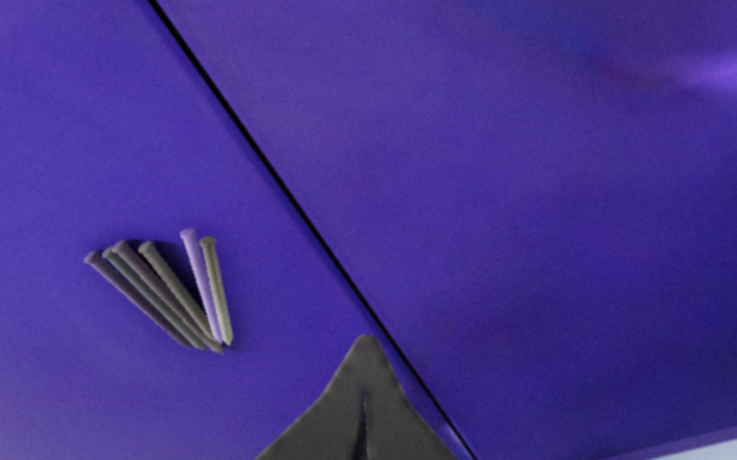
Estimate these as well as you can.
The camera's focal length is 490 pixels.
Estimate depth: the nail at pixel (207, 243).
156 millimeters from the camera.
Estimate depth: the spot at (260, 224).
158 millimeters from the camera.
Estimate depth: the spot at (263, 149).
143 millimeters from the camera.
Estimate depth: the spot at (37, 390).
205 millimeters from the camera.
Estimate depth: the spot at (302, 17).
123 millimeters from the camera.
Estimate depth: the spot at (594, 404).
210 millimeters from the camera.
